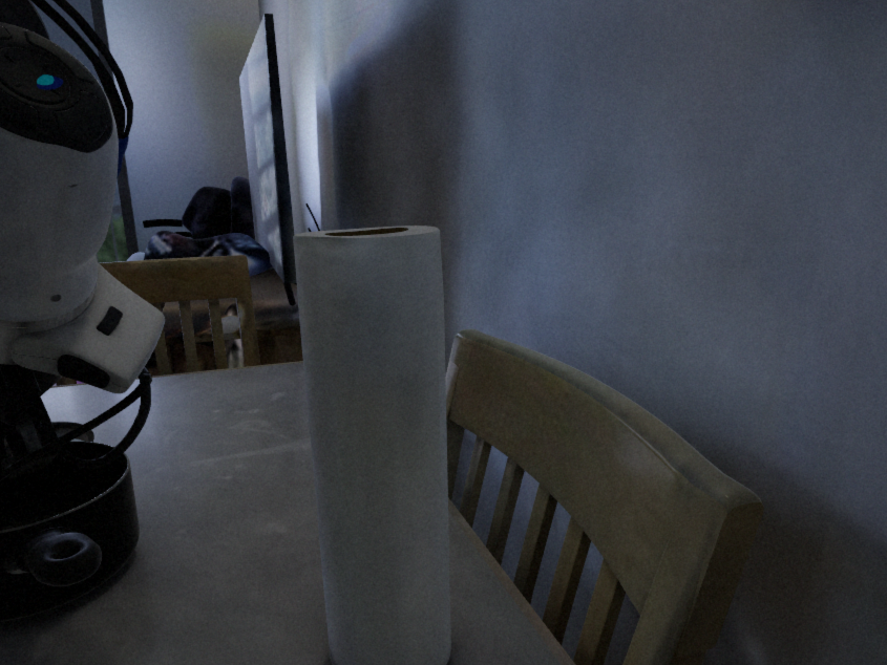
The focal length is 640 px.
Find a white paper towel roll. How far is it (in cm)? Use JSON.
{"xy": [398, 355], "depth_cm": 33.4}
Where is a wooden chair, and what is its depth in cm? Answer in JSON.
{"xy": [166, 274], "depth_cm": 140.8}
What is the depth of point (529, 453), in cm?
58.6
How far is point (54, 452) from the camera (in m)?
0.451
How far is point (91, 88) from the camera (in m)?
0.307
